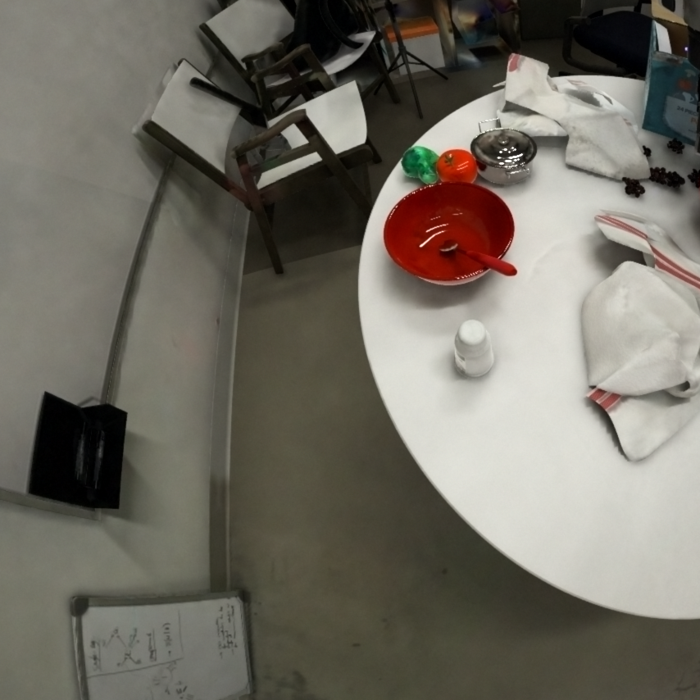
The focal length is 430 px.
Query: How far would I have to move to get from the backpack at column 311, row 26 to the armchair at column 180, row 113 in a straight line?
A: 59.8 in
B: 30.8 in
Result: B: 30.8 in
Query: Please determine how far apart the white red striped towel at column 641, row 314 and the spot at pixel column 57, row 302 are.
A: 20.5 in
B: 10.5 in
C: 39.8 in
D: 77.4 in
Result: C: 39.8 in
Query: What distance is the backpack at column 311, row 26 from the camera at?
A: 56.1 in
B: 30.6 in
Result: A: 56.1 in
Query: Does the camera see the white red striped towel at column 641, row 314 from a shorter distance than the whiteboard at column 131, row 641?
A: Yes
B: No
Result: A: Yes
Query: i need the depth for the spot at pixel column 21, row 483
A: 23.4 in
B: 34.4 in
Result: A: 23.4 in
Query: Say the depth of the armchair at column 180, row 113.
A: 85.9 in
B: 43.9 in
Result: B: 43.9 in
Query: depth of the spot at pixel column 23, row 604
A: 20.1 in
B: 10.5 in
Result: A: 20.1 in
